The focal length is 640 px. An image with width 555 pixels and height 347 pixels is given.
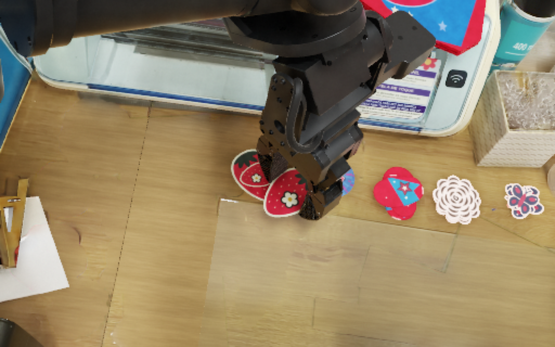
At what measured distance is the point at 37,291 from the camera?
665 millimetres

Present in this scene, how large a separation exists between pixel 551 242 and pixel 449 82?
22.7 centimetres

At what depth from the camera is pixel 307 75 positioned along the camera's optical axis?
45.8 centimetres

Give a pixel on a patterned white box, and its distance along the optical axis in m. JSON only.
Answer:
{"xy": [530, 143], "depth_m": 0.734}

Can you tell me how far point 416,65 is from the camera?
58.8 centimetres

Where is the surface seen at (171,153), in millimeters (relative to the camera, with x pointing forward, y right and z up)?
(749, -123, 23)

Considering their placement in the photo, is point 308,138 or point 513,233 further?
point 513,233

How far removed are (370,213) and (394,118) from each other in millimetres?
113

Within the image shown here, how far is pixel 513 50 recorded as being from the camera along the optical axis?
737 millimetres

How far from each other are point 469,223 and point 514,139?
0.11m

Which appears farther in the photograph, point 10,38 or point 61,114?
point 61,114

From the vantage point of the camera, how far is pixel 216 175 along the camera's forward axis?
2.442ft

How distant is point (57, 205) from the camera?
708mm

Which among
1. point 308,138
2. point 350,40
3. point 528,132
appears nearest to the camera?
point 350,40

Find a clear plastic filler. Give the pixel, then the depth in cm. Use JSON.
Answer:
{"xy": [521, 103], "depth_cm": 73.1}

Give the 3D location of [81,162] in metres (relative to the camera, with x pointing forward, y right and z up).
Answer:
(0.733, -0.222, 0.013)

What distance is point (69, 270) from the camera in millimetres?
680

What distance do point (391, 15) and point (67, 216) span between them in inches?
15.81

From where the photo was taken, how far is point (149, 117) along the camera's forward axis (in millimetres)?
766
